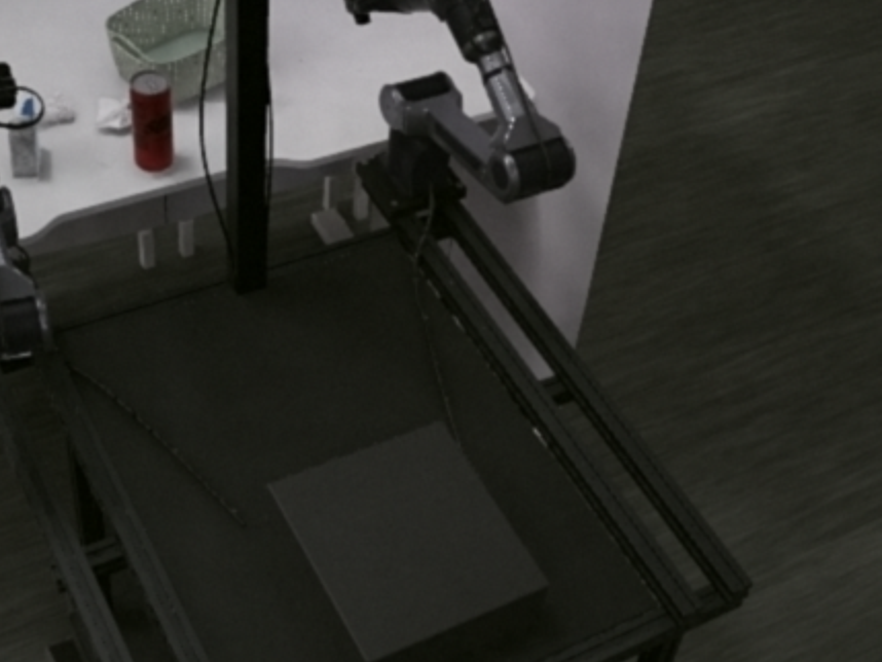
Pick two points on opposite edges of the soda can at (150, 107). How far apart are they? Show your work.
True span: about 14.8 cm
Opposite edges: (149, 70), (153, 172)
Span in pixels = sqrt((153 - 149)^2 + (172 - 70)^2) = 102 px
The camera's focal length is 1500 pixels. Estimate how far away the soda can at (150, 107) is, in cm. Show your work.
Depth = focal length * true span / span in pixels = 1500 * 14.8 / 102 = 217.6 cm
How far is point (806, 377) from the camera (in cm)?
304.9
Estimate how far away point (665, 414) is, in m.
2.93
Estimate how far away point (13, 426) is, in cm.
178.5
